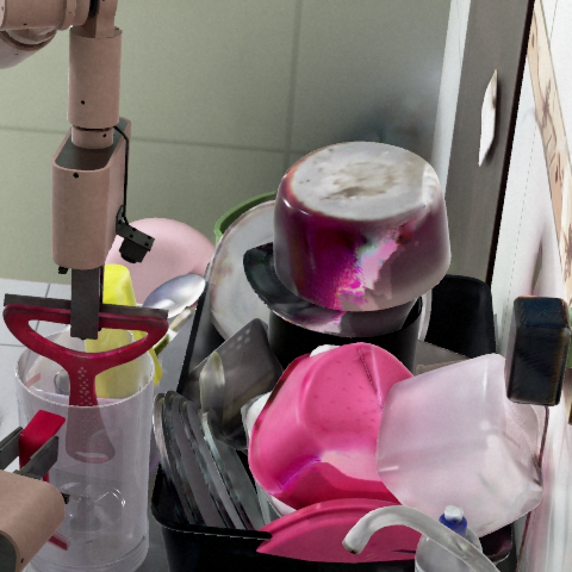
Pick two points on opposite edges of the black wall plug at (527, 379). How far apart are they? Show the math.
Real span ≈ 5.0 cm
Endpoints: (504, 376), (562, 384)
Span in pixels = √((562 - 504)² + (384 - 376)²) = 59 px
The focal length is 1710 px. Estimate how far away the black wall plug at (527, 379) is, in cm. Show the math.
Distance from the camera = focal length × real span / span in pixels = 1710 × 5.0 / 59 = 144.9 cm
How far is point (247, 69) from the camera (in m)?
3.55
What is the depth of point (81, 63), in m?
1.50
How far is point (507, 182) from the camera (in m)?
2.14
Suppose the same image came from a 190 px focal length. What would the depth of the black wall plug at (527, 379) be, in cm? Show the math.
Distance from the camera = focal length × real span / span in pixels = 190 × 5.0 / 59 = 16.1 cm
